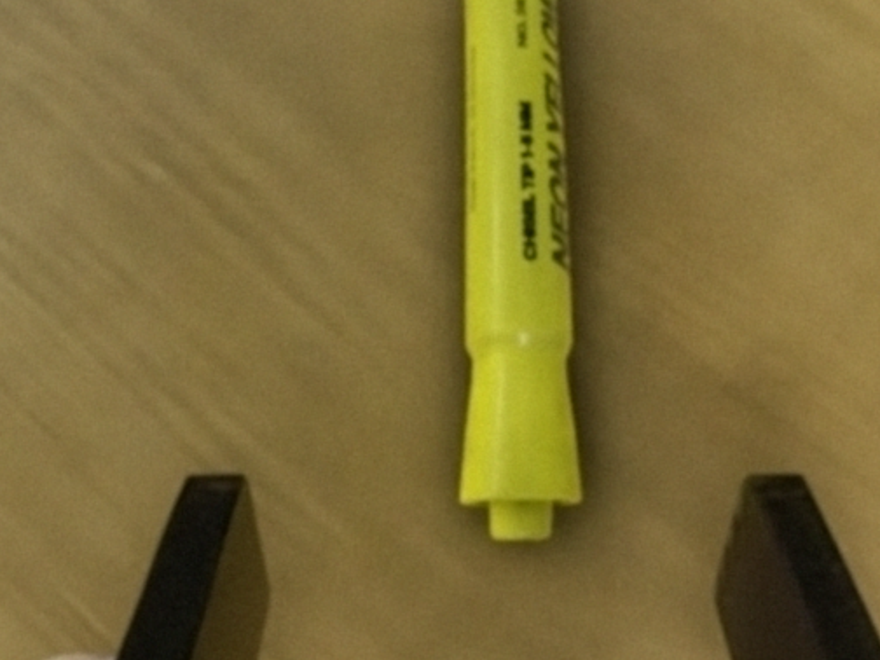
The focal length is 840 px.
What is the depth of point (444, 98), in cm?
15.9
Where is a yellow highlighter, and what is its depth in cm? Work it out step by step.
Position in the image: (500, 266)
Edge pixels: (466, 127), (562, 126)
Apparent size = √((562 − 466)² + (127 − 126)²) = 96 px
True size ≈ 1.6 cm
Depth = focal length × true size ÷ apparent size = 840 × 1.6 ÷ 96 = 14.0 cm
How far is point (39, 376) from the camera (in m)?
0.144
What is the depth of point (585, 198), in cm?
15.3
